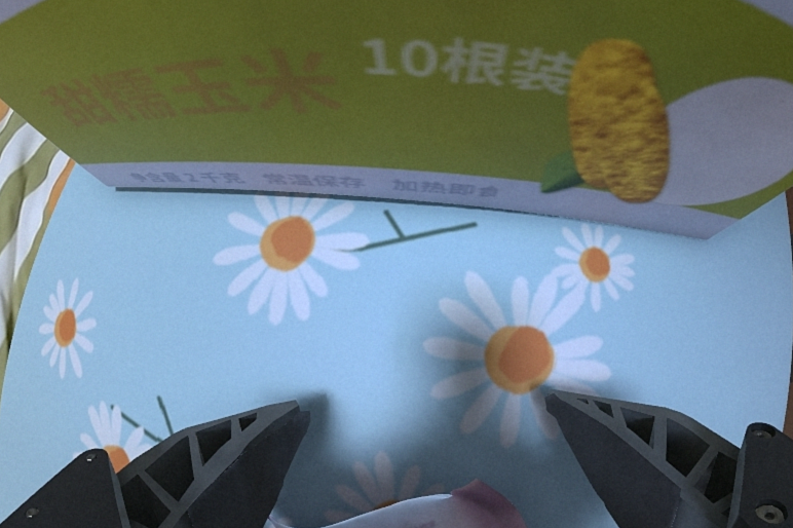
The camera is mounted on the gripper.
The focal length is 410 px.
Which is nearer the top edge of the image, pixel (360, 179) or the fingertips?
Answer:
Pixel (360, 179)
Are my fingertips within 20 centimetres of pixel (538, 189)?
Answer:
Yes
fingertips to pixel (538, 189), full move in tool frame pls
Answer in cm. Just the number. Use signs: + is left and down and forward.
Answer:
-4.2, -6.8, +3.4
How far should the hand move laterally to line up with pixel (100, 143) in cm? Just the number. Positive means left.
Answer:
+13.0
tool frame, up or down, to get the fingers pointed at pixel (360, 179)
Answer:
up
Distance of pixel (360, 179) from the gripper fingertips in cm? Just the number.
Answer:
8.5
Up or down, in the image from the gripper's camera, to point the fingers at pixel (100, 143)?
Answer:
up
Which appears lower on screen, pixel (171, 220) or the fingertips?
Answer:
The fingertips
